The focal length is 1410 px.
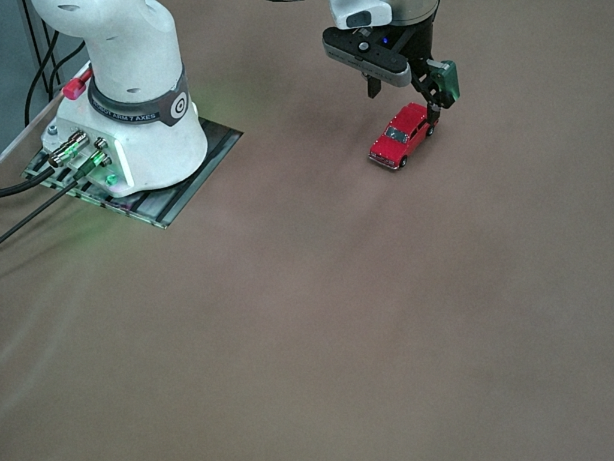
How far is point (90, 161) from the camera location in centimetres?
179.9

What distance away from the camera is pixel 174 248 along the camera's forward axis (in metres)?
1.79

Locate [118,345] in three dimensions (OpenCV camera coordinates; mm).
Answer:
(-227, 138, 1694)

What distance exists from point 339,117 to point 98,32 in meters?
0.45

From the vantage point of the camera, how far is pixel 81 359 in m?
1.68

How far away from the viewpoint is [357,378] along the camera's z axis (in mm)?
1644

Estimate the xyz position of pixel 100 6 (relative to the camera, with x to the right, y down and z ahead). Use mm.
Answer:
(-227, -245, 1547)

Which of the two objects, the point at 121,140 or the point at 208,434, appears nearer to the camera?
the point at 208,434

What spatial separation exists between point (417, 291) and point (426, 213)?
12.6 cm

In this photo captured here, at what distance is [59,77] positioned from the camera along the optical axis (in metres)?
3.06

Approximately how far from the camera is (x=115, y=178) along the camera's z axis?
182.9 centimetres

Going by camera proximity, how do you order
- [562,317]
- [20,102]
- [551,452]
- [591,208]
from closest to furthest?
[551,452] → [562,317] → [591,208] → [20,102]

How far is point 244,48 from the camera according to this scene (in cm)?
202.7

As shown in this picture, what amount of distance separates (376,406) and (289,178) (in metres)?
0.38

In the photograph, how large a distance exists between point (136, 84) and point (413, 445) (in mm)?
548

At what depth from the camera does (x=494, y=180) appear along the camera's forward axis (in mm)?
1835

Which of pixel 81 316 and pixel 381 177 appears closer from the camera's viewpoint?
pixel 81 316

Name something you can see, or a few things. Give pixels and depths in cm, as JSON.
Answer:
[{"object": "red toy car", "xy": [403, 136], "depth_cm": 185.2}]
